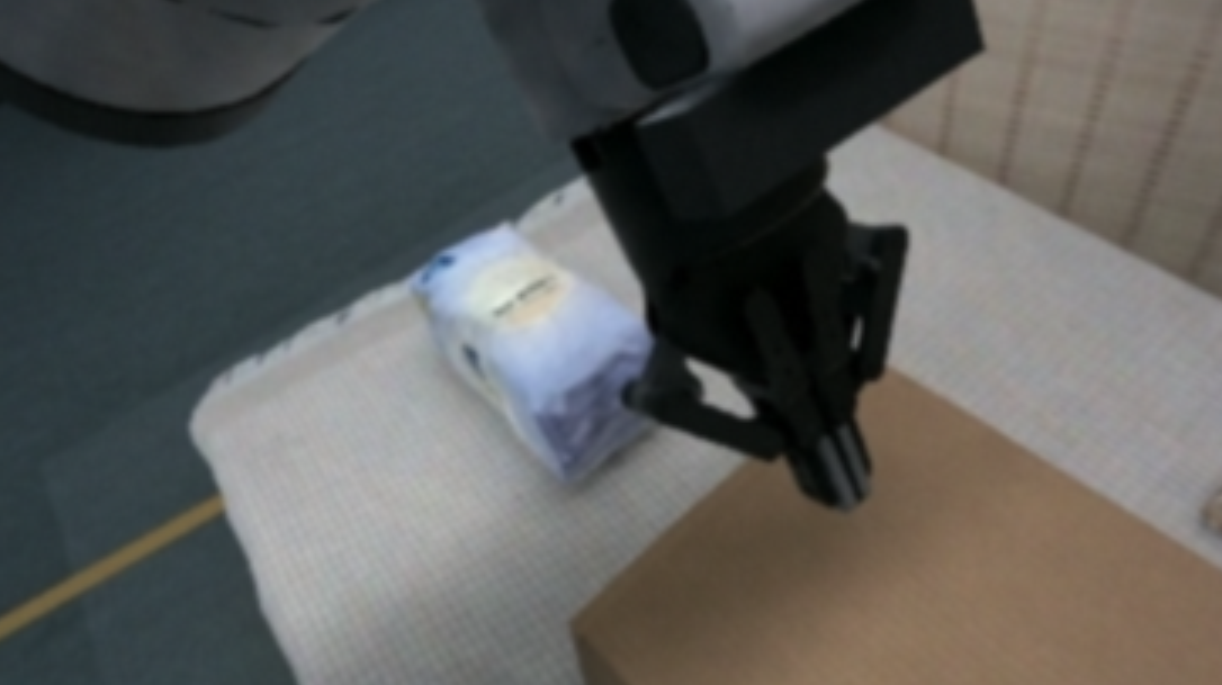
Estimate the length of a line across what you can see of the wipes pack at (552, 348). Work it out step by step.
Physical size ≈ 21.4 cm
Edge pixels: (457, 246), (634, 435)
Apparent size = √((634 - 457)² + (435 - 246)²) = 259 px
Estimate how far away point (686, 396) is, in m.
0.261
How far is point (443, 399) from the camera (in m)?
0.668
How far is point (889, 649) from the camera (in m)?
0.375
